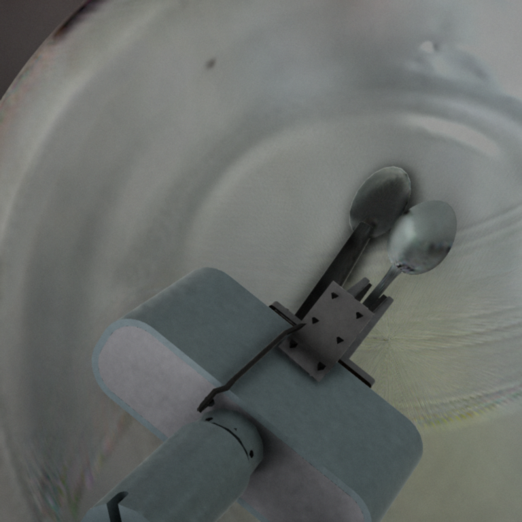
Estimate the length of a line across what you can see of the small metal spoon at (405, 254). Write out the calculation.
True size ≈ 3.1 cm
Opposite edges: (388, 236), (424, 273)
Size in pixels = √((424 − 388)² + (273 − 236)²) = 52 px
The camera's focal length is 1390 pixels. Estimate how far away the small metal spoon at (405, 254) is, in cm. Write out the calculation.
Depth = focal length × true size ÷ size in pixels = 1390 × 3.1 ÷ 52 = 82.9 cm
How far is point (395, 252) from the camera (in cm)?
82.4
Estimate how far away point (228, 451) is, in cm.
62.0
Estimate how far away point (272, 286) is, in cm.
88.0
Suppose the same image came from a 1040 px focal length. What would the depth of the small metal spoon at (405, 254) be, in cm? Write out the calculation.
Depth = focal length × true size ÷ size in pixels = 1040 × 3.1 ÷ 52 = 62.0 cm
